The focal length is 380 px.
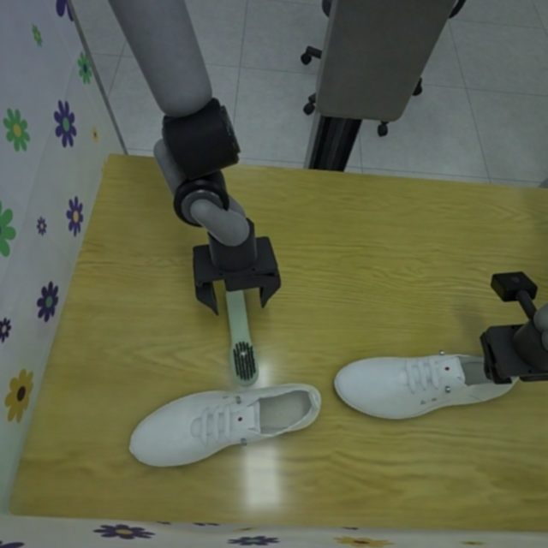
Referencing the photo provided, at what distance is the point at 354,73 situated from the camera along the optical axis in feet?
2.118

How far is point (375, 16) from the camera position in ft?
1.844

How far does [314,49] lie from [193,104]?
1885 mm

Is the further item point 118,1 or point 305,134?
point 305,134

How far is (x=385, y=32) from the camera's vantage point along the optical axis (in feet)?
1.908

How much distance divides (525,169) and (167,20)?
6.577 ft

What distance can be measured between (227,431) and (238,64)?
6.488ft

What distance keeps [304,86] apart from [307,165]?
1095 mm

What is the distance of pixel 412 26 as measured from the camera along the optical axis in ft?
1.881

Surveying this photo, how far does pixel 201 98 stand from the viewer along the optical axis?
342mm

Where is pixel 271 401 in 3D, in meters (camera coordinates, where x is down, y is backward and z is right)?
(0.185, -0.559, -0.004)

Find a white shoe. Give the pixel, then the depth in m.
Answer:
(168,439), 0.494 m

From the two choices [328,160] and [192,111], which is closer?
[192,111]

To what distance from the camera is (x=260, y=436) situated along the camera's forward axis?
476mm

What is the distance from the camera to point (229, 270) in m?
0.466

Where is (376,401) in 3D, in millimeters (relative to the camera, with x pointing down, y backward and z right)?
(182, -549, 146)

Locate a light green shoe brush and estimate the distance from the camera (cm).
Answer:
[238, 317], 60.8 cm

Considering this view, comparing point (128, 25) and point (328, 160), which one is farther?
point (328, 160)

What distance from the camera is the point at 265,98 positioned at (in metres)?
1.891
